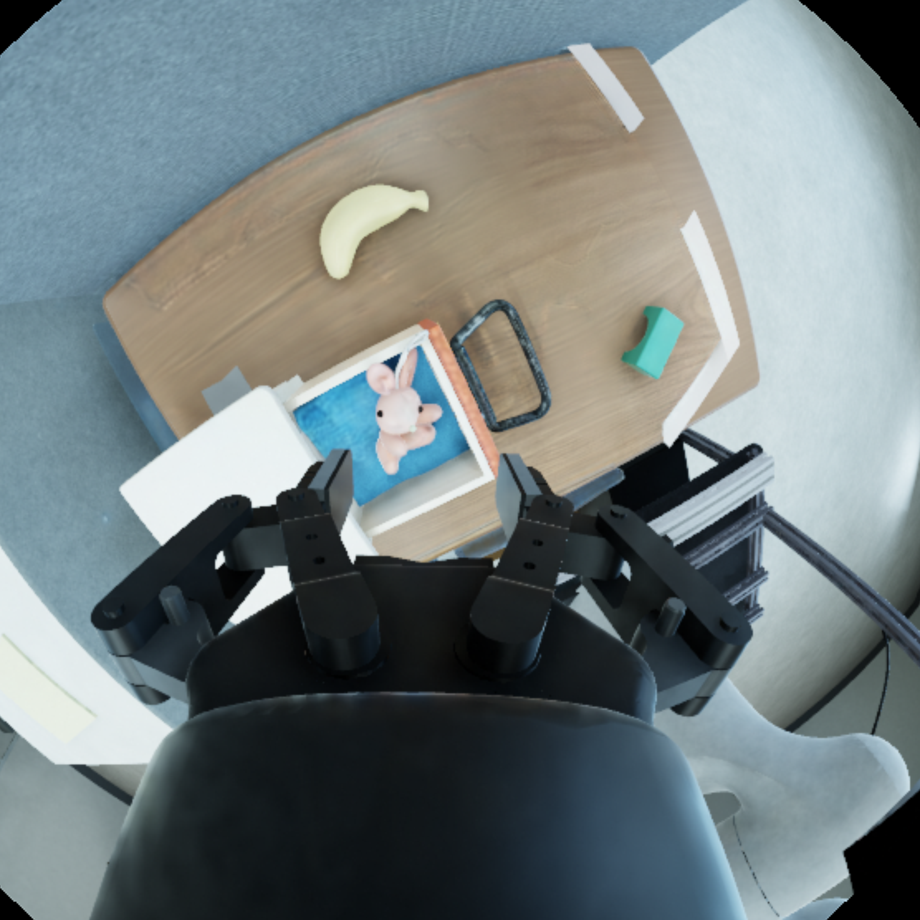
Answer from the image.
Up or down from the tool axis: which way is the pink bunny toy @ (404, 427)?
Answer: down
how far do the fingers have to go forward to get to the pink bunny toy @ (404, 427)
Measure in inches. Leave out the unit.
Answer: 4.3
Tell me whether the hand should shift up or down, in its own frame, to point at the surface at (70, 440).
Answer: down
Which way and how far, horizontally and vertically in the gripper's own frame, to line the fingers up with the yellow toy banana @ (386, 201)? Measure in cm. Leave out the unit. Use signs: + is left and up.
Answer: 2.9, 14.2
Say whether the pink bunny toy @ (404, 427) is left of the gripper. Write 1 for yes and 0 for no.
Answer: 1
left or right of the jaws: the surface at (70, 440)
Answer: left
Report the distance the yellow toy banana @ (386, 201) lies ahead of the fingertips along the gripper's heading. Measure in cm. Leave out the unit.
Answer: 17.2
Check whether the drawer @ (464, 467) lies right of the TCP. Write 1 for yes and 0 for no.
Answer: 1
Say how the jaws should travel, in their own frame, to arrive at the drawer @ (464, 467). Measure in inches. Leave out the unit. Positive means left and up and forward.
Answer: -1.1, -2.3, 5.7
